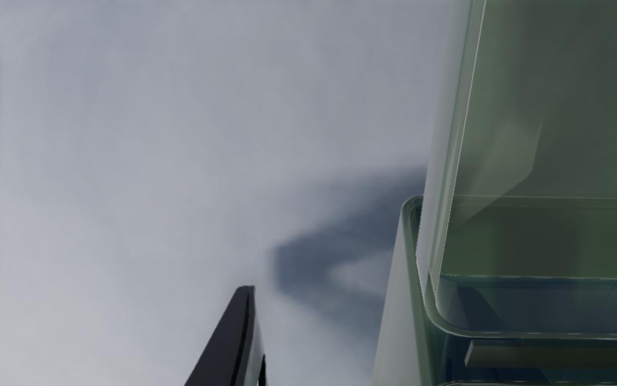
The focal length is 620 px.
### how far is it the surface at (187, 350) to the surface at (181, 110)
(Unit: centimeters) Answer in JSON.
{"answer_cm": 6.7}

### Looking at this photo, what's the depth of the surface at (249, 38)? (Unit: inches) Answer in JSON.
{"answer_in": 3.6}

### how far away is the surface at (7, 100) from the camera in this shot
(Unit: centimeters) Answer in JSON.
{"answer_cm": 9.8}

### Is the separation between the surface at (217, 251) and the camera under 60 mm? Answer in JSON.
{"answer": false}

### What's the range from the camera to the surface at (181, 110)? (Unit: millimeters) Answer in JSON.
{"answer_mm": 99}

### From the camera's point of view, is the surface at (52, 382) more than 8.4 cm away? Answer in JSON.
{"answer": true}

